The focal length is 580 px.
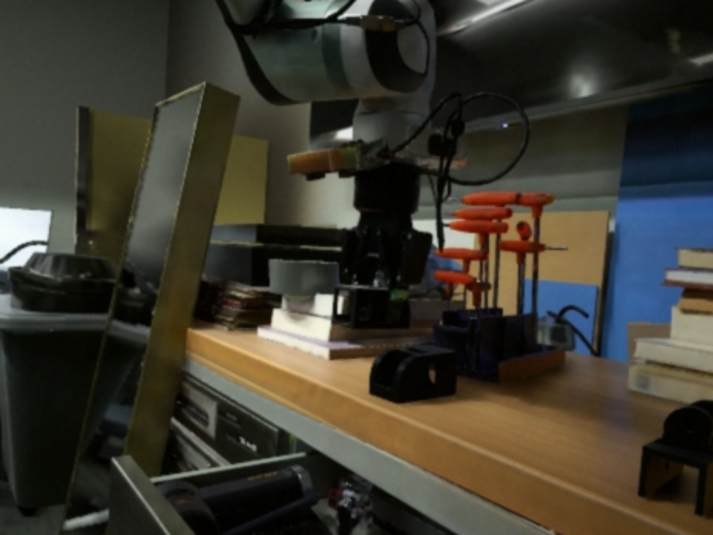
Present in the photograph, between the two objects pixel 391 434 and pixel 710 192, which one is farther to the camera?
pixel 710 192

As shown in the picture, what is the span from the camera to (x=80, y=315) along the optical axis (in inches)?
46.06

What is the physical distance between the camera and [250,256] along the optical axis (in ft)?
3.273

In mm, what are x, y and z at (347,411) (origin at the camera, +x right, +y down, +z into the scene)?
(-9, 142, 570)

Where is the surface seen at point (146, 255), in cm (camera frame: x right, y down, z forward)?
(-37.1, -2.2, 102.3)

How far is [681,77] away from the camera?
3.095 feet

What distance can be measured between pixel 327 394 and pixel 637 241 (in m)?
0.853

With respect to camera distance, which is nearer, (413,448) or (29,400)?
(413,448)

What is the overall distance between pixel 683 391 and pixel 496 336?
0.209 metres

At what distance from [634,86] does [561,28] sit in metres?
0.212

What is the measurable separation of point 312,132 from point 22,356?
1.105m

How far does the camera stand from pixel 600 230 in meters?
1.209

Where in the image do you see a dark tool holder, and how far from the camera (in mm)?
(491, 351), 714 mm

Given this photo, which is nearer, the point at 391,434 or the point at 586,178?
the point at 391,434

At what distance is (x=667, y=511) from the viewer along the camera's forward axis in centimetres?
33.4

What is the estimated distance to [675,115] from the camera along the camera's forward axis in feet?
3.686

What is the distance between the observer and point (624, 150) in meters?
1.205

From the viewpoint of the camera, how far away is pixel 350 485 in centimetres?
56.9

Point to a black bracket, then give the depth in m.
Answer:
(683,445), 0.351 m

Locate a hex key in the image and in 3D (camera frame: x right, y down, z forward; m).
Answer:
(511, 200), at (0.223, -0.097, 0.833)
